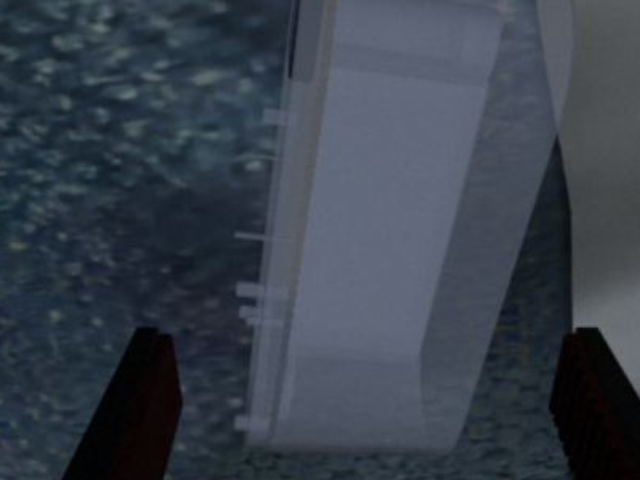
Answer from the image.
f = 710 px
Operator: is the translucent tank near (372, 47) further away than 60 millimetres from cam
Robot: yes
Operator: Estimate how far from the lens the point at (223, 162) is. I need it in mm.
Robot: 245 millimetres
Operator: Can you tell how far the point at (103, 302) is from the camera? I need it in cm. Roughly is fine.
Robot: 27 centimetres
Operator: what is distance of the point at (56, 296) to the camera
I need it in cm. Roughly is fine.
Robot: 27 centimetres
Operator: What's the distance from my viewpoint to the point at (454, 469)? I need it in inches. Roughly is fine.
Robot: 12 inches
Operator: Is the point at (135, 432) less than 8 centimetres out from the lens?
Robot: no
